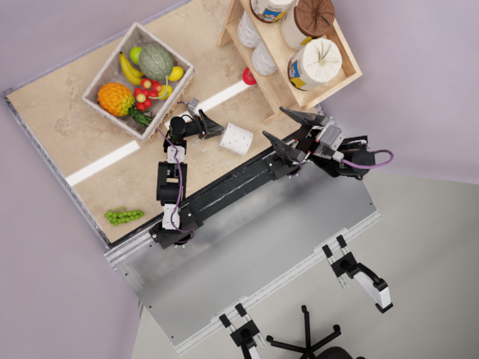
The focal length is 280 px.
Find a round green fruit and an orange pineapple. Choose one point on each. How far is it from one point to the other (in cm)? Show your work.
Round green fruit: pixel (158, 60), depth ≈ 96.7 cm
Orange pineapple: pixel (114, 101), depth ≈ 97.1 cm
Difference across the image ≈ 21.1 cm
Depth difference = 97.1 − 96.7 = 0.4 cm
Total distance = √(difference across the image² + depth difference²) = √(21.1² + 0.4²) = 21.1 cm
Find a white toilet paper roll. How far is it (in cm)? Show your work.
Pixel: (236, 139)
Edge pixels: (230, 150), (241, 127)
Apparent size = √((241 − 230)² + (150 − 127)²) = 25 px
Actual size ≈ 10.6 cm
Depth = focal length × actual size ÷ apparent size = 280 × 10.6 ÷ 25 = 118.7 cm
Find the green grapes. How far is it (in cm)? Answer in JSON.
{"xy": [109, 215], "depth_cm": 115.2}
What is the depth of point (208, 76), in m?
1.206
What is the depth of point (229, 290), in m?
1.321
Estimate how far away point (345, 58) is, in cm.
82.7
